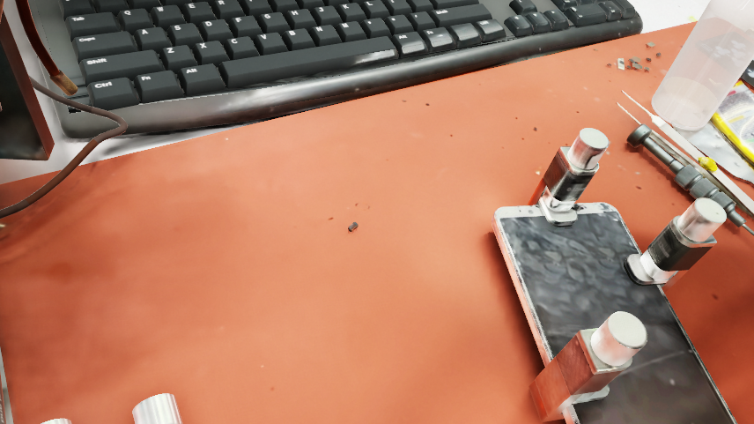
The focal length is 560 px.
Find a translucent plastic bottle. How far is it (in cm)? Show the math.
Pixel: (693, 106)
Edge pixels: (687, 39), (739, 77)
Apparent size = sqrt((739 - 687)**2 + (77 - 39)**2) = 64 px
Physical size ~ 4.2 cm
Distance = focal length * physical size / apparent size = 560 * 4.2 / 64 = 36.8 cm
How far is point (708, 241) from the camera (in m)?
0.26
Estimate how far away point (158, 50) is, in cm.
33.2
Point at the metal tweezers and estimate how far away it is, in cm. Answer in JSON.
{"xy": [710, 165], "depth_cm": 35.9}
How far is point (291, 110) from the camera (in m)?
0.34
